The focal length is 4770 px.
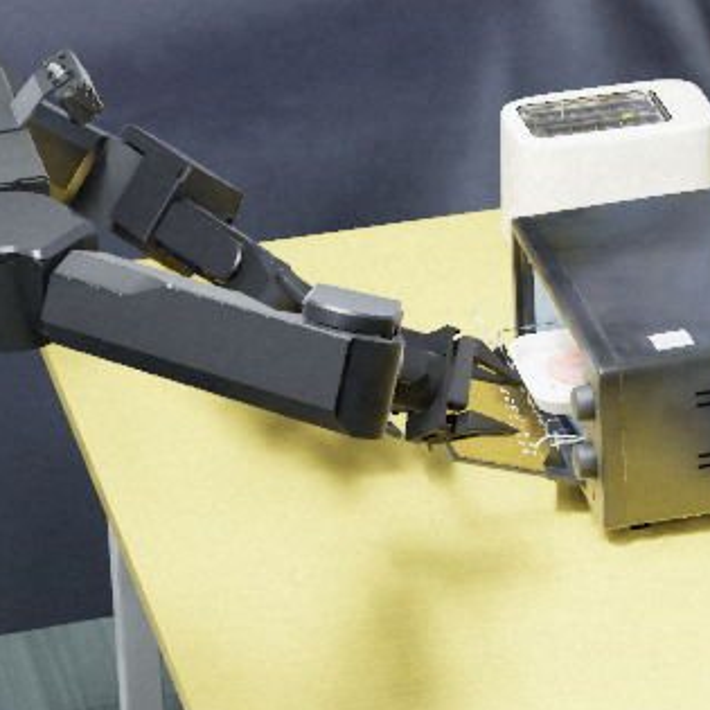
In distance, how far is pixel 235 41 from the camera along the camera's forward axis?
5636mm

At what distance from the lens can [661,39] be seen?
550.8 cm

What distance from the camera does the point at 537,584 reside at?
4.556m

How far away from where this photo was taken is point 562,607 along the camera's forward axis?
4.518 metres

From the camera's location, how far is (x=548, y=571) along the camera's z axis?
457.7 cm

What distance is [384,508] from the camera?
4696 millimetres

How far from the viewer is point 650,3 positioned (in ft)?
18.043

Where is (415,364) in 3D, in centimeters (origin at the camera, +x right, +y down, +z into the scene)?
(5.6, 0.8, 440.8)

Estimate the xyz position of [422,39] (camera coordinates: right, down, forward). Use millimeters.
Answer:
(80, -373, 5633)

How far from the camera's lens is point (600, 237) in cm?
476.1

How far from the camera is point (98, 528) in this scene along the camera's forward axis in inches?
233.16

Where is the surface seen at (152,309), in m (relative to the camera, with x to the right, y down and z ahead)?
(-0.177, -0.039, 4.154)
